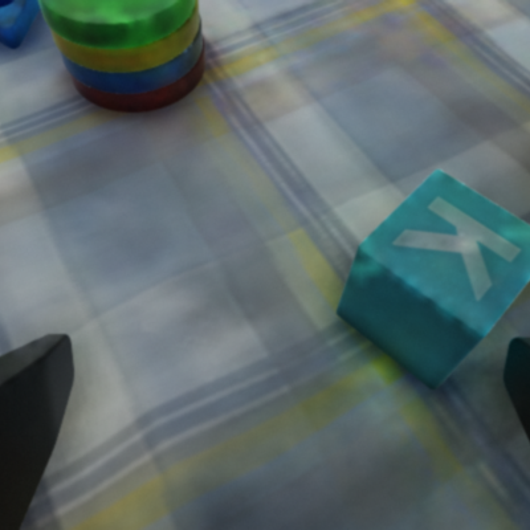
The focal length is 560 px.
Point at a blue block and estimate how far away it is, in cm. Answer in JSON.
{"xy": [441, 297], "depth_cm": 10.5}
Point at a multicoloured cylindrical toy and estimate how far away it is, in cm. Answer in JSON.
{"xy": [130, 61], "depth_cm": 15.5}
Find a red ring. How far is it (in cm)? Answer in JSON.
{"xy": [113, 101], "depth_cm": 17.0}
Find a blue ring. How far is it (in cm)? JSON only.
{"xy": [188, 57], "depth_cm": 16.7}
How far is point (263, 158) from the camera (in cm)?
16.4
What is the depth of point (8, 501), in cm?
8.6
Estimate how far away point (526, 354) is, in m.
0.10
